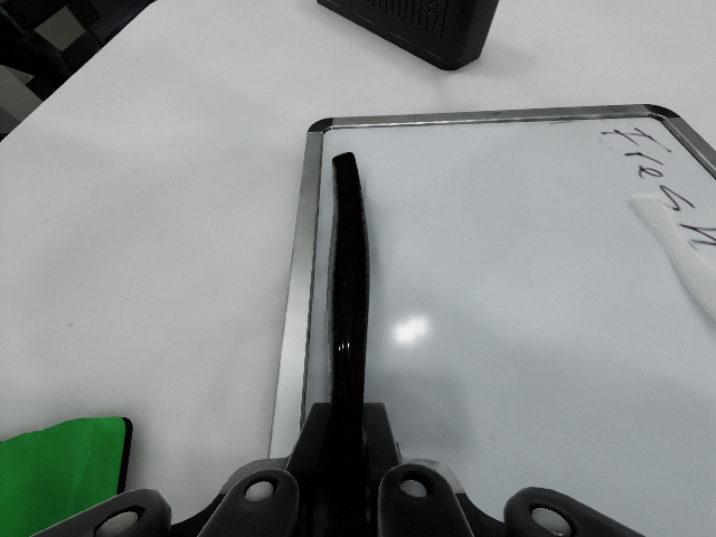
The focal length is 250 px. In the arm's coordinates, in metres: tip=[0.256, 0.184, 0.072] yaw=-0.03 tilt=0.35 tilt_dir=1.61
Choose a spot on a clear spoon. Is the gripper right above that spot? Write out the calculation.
Clear spoon: pixel (680, 253)
Spot straight below the gripper: (351, 424)
Offset right in the picture ≈ 0.174 m
Offset up in the picture ≈ 0.078 m
Picture right, in the arm's axes = (cos(yaw), sin(yaw)) = (cos(-0.03), sin(-0.03)) = (1.000, -0.030)
Picture up, in the arm's axes = (-sin(yaw), cos(yaw)) = (0.030, 1.000)
Move = offset right × picture right + offset up × picture up = 0.174 × (1.000, -0.030) + 0.078 × (0.030, 1.000) = (0.176, 0.073) m
Goal = tip + move = (0.256, 0.184) + (0.176, 0.073) = (0.432, 0.257) m
Distance to move = √(0.176² + 0.073²) = 0.191 m
Lined up (within 0.02 m)? 0.191 ≥ 0.02, so no
